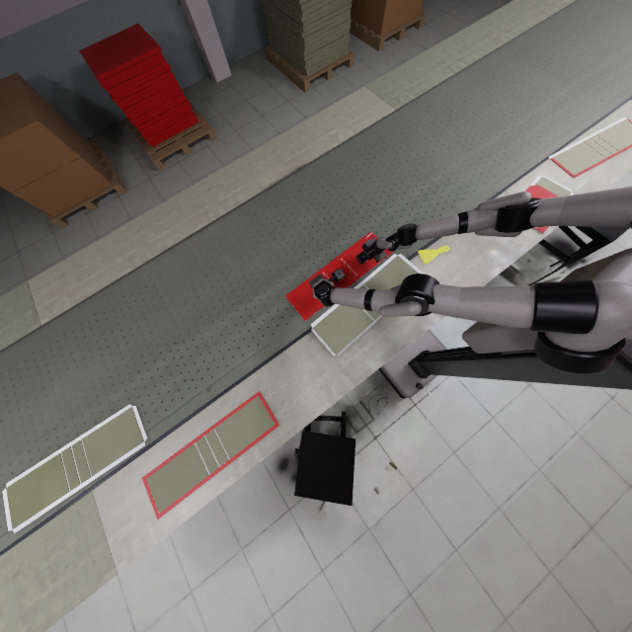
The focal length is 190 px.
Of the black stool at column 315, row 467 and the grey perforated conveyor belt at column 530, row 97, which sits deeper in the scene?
grey perforated conveyor belt
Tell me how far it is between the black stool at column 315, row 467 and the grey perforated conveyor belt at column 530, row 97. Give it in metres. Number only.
2.48
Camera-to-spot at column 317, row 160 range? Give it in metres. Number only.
1.14
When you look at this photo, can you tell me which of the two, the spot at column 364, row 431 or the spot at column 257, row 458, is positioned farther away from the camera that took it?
spot at column 364, row 431
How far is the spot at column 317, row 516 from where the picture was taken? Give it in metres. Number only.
1.35
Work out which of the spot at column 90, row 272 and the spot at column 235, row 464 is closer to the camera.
spot at column 235, row 464
